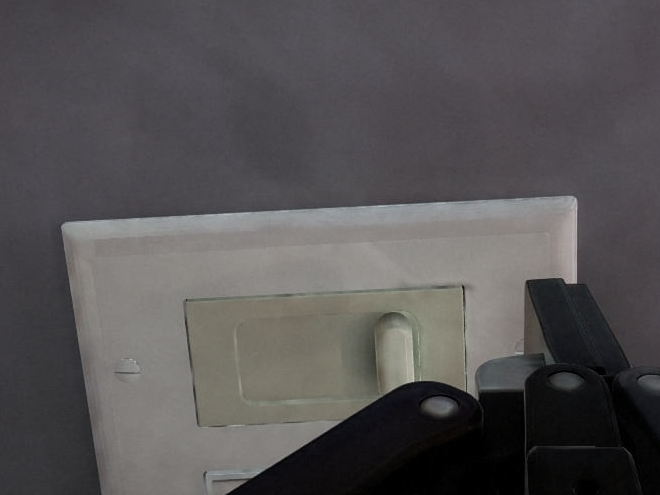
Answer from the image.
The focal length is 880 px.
Determine the axial distance between the fingertips and the dimmer slider.
A: 4.7 centimetres B: 7.0 centimetres C: 3.2 centimetres D: 2.1 centimetres
Answer: C: 3.2 centimetres
Which ways, and how much each, should the gripper shift so its fingertips land on the point at (79,439)?
A: left by 11.0 centimetres, up by 5.0 centimetres, forward by 4.0 centimetres B: left by 11.0 centimetres, down by 5.0 centimetres, forward by 4.0 centimetres C: right by 11.0 centimetres, down by 5.0 centimetres, forward by 4.0 centimetres D: right by 11.0 centimetres, up by 5.0 centimetres, forward by 4.0 centimetres
Answer: B: left by 11.0 centimetres, down by 5.0 centimetres, forward by 4.0 centimetres
How far off is the point at (359,173) from the hand's fingertips?
A: 8.8 centimetres B: 6.3 centimetres C: 12.3 centimetres D: 17.2 centimetres
Answer: B: 6.3 centimetres
Move the end effector until it points at the point at (78,144) — how far in each direction, sideways and vertical?
A: left by 10.4 centimetres, up by 2.6 centimetres B: right by 10.4 centimetres, up by 2.6 centimetres C: left by 10.4 centimetres, down by 2.6 centimetres D: right by 10.4 centimetres, down by 2.6 centimetres
Answer: A: left by 10.4 centimetres, up by 2.6 centimetres
Should the end effector go left or right so it's aligned with the dimmer slider?
A: left B: right
Answer: A: left
Along the line the hand is pointing, how far ahead of the fingertips does the point at (78,144) lie?
A: 4.4 centimetres B: 3.2 centimetres
Answer: A: 4.4 centimetres
